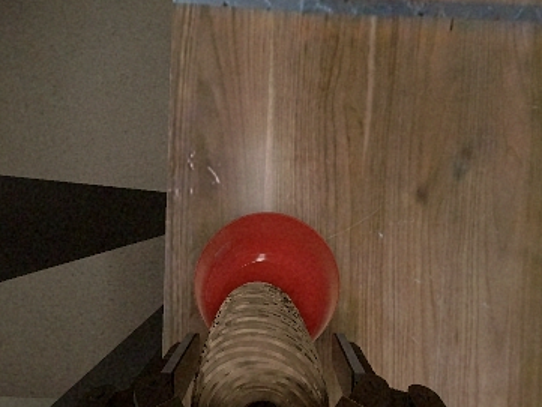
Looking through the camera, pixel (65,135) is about 1154 mm away.
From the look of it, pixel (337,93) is 251 mm from the camera.
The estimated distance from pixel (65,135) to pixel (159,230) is 897 mm.
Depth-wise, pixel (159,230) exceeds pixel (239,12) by 461 mm.
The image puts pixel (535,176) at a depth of 245 mm.
